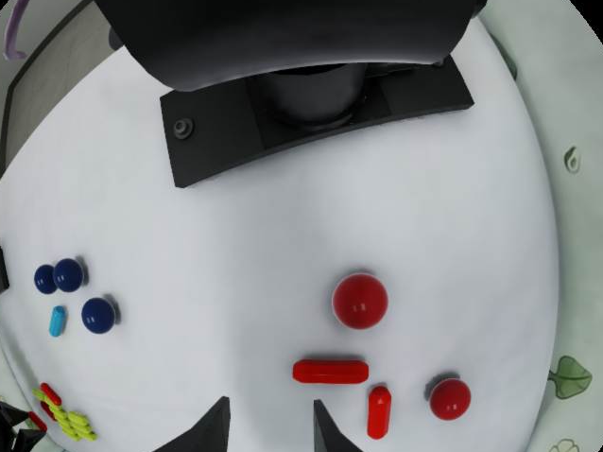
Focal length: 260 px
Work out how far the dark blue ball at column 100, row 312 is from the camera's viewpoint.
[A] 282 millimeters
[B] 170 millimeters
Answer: [B]
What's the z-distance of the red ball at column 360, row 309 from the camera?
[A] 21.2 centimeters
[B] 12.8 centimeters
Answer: [B]
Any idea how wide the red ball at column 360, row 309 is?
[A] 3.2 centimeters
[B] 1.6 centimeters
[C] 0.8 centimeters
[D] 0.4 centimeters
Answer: [A]
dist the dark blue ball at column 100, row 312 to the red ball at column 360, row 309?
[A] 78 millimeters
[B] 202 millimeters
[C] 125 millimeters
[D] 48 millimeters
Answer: [B]
